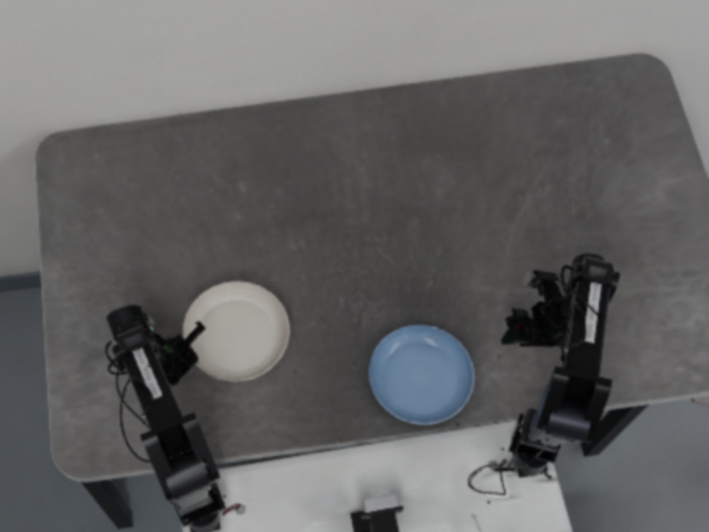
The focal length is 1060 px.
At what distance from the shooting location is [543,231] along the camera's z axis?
217.7 cm

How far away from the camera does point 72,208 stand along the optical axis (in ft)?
7.04

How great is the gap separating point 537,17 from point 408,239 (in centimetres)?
52.6

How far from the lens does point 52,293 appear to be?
2.06 metres

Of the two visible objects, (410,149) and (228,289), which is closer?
(228,289)

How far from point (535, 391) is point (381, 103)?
70.2 centimetres

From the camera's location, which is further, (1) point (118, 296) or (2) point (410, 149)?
(2) point (410, 149)

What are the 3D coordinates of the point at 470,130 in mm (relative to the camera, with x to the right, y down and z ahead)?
(245, -288, 2270)

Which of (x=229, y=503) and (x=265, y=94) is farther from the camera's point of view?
(x=265, y=94)

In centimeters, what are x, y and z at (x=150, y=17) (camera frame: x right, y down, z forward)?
(-37.8, -46.3, 196.2)

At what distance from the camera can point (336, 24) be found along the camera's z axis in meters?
2.09

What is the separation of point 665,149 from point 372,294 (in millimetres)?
708

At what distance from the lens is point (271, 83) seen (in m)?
2.23

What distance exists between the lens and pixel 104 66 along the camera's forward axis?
206.8 cm

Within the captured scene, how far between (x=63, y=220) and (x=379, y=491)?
32.99 inches

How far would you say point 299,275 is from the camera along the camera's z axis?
82.99 inches

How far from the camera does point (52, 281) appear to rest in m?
2.08
